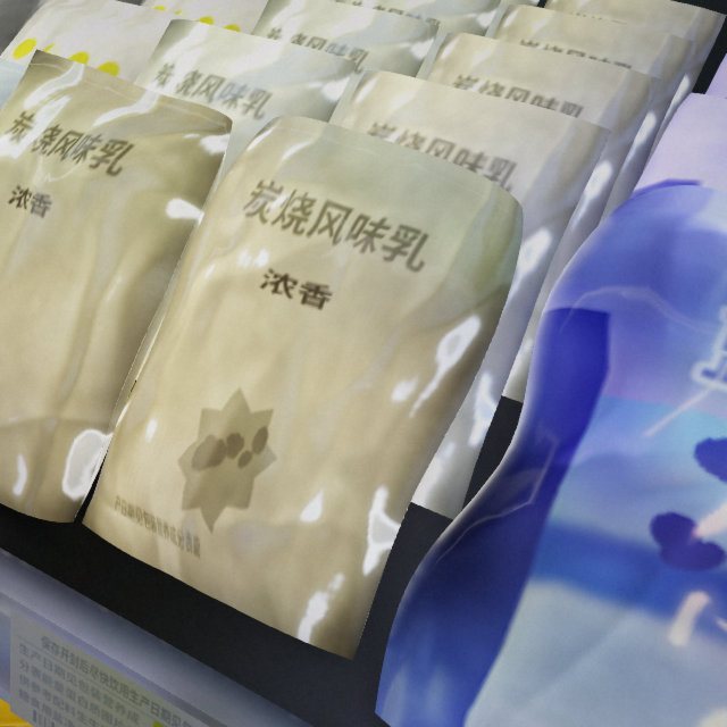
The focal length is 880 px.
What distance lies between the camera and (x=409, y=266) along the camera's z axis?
20.5 cm

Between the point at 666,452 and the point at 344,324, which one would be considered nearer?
the point at 666,452

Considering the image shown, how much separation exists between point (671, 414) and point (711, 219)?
59 millimetres

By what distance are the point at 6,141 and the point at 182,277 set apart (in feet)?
0.22

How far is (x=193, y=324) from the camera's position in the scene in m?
0.22

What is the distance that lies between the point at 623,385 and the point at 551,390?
1.8 cm

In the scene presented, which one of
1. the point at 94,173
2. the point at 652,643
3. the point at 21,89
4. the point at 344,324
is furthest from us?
the point at 21,89

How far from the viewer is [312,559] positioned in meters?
0.20

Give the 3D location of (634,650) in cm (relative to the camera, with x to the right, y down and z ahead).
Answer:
(5.2, 5.6, 17.1)

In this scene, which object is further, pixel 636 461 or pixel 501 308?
pixel 501 308

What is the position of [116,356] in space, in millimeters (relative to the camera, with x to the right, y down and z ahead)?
(-66, -2, 235)

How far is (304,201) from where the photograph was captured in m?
0.22

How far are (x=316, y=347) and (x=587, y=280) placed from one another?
64mm

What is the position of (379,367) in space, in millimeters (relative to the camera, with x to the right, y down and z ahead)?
(4, 1, 202)

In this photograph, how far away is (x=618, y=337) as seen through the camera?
19.0cm

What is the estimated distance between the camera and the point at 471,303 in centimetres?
20.6

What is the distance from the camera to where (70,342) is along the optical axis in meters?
0.23

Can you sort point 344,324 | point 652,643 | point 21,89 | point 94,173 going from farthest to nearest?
point 21,89, point 94,173, point 344,324, point 652,643

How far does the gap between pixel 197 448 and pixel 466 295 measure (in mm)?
73

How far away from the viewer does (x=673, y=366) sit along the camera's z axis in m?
0.18

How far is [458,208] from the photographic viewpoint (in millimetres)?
215

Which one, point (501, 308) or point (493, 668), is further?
point (501, 308)
